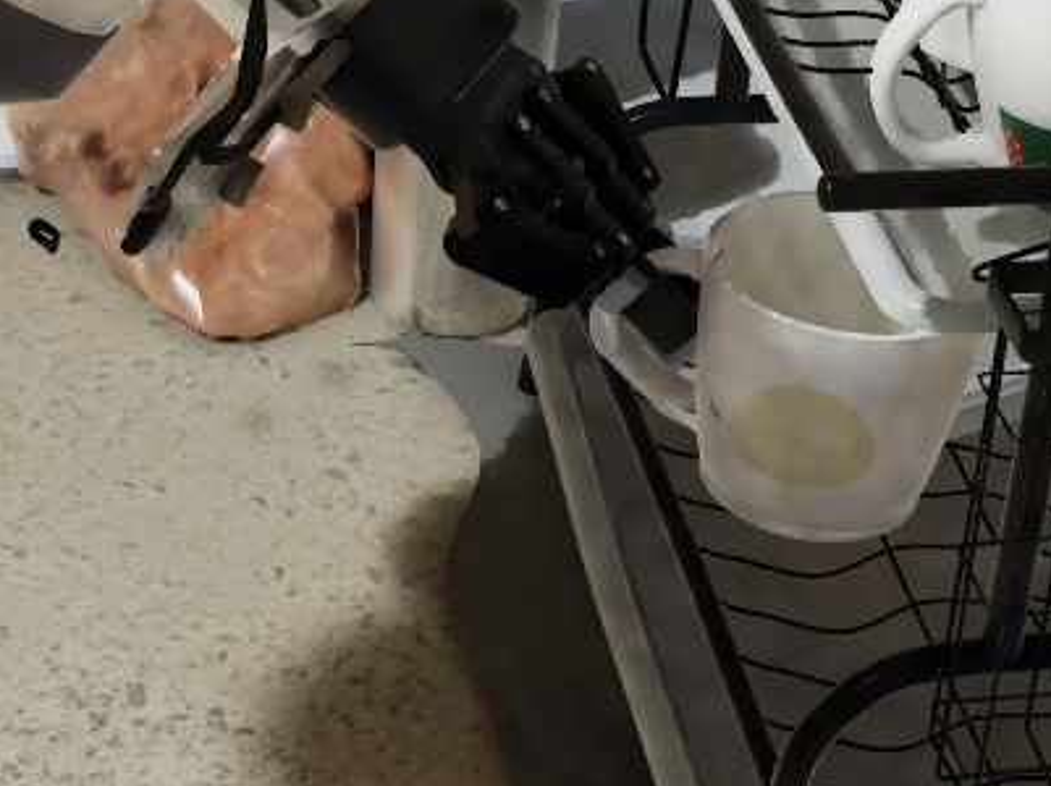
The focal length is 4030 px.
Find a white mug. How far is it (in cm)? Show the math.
Location: (847, 410)
Endpoints: (652, 251), (925, 481)
Apparent size = √((925 − 652)² + (481 − 251)²) = 357 px
Real size ≈ 13.2 cm
Depth = focal length × real size / apparent size = 4030 × 13.2 / 357 = 149.0 cm
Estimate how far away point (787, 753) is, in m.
1.403
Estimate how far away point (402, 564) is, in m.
1.666
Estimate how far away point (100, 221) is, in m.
1.822
